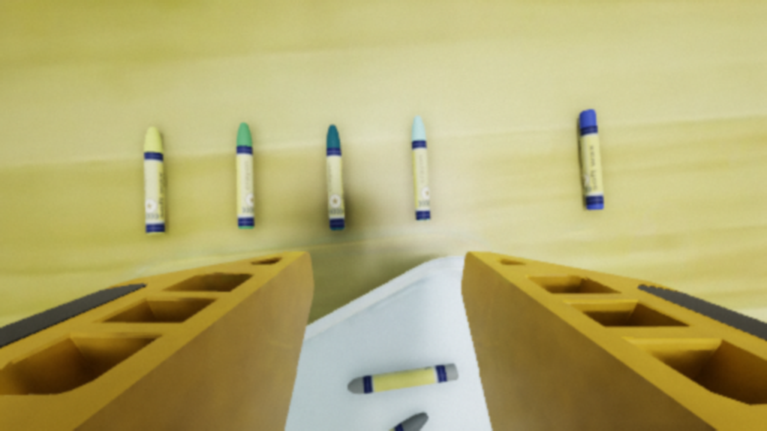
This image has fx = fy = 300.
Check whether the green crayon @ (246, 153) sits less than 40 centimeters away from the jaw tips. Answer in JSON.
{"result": true}
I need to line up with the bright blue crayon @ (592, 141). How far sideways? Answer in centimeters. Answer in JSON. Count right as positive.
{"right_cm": 14.2}
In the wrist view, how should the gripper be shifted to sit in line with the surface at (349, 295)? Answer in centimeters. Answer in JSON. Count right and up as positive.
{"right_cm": -2.4, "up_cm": -9.5}
